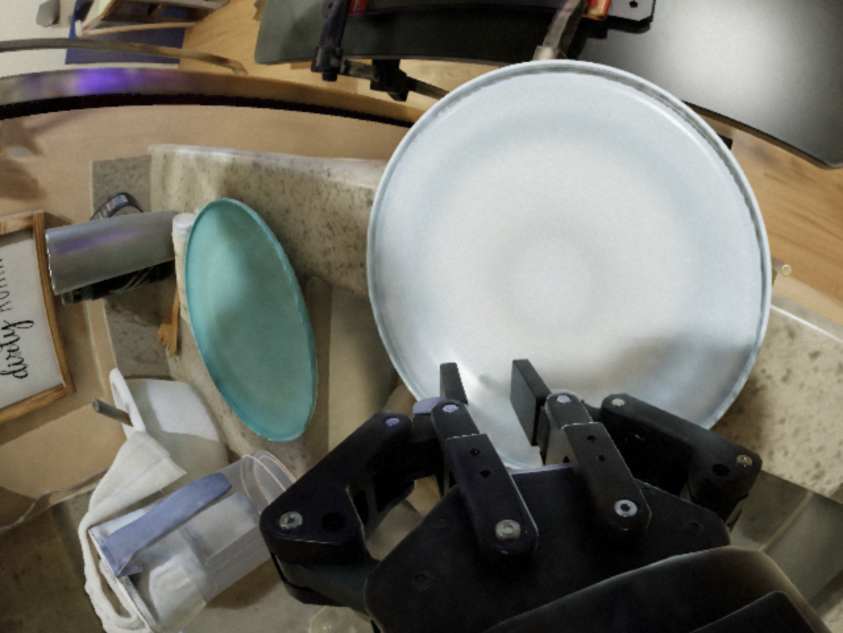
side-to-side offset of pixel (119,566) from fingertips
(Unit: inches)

left 12.0

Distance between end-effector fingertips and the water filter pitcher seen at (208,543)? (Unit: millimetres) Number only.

369

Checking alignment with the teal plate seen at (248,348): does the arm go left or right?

left

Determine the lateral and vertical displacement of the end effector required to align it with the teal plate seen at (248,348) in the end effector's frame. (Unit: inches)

left 8.4 / down 2.9

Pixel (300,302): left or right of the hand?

left

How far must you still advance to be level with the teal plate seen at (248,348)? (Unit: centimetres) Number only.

23.4

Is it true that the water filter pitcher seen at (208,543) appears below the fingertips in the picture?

yes

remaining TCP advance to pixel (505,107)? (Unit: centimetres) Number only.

4.1

